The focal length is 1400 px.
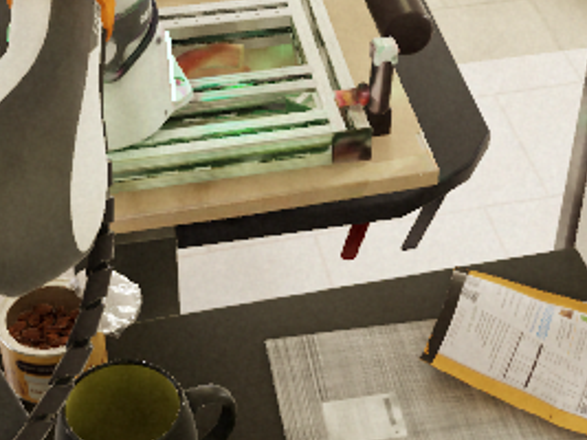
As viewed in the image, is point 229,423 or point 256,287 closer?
point 229,423

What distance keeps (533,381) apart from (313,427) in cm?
18.2

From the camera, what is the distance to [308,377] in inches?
45.72

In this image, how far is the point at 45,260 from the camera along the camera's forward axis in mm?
615

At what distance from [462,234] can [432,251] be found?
7.1 centimetres

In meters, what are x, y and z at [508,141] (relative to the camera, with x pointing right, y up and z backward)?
(0.397, 0.144, -2.566)

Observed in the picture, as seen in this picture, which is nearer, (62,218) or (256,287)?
(62,218)

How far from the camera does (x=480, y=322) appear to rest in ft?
3.785

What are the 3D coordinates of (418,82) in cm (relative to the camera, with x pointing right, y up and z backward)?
(15.3, 16.7, -169.6)

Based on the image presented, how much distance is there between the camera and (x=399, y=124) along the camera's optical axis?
1434 millimetres

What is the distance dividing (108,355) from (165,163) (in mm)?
233

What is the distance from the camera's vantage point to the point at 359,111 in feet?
4.547

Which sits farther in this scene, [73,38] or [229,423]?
[229,423]

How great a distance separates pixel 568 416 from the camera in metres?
1.119

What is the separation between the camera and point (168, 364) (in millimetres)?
1174

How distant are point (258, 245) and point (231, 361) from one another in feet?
3.885

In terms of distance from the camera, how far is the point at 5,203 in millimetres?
591
